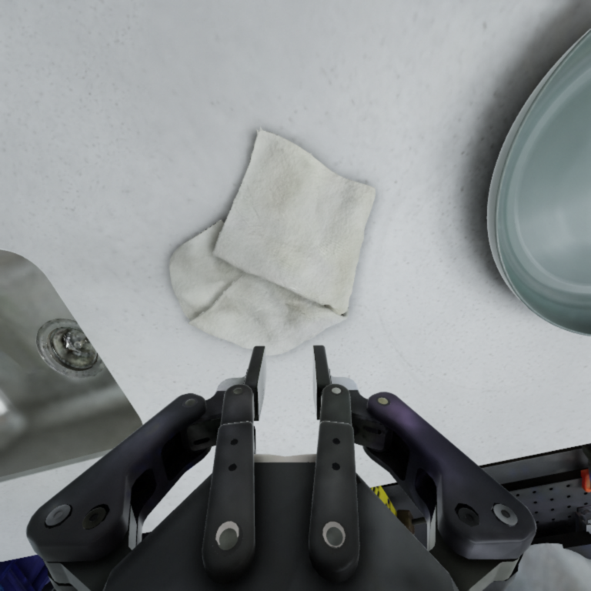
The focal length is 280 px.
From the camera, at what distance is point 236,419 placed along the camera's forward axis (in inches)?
4.18

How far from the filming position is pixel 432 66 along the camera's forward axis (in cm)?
21.1

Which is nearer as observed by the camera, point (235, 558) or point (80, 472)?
point (235, 558)

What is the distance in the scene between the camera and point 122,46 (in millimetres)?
213

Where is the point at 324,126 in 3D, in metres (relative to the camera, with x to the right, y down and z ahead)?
(0.023, -0.135, 0.227)

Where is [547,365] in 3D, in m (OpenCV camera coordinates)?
(0.262, 0.072, 0.295)

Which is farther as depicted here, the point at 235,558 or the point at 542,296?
the point at 542,296

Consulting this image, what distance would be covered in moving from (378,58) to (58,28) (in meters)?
0.239

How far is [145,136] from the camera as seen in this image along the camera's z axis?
23.3 cm

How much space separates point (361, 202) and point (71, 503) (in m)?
0.236

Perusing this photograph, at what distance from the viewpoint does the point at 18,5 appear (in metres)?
0.206

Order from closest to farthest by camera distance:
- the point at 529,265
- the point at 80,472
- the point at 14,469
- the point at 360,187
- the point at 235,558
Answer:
the point at 235,558, the point at 360,187, the point at 529,265, the point at 80,472, the point at 14,469

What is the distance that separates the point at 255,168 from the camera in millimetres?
234

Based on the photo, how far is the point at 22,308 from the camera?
18.01 inches

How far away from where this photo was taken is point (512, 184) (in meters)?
0.231

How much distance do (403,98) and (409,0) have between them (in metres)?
0.058

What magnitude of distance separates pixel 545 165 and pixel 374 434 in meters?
0.257
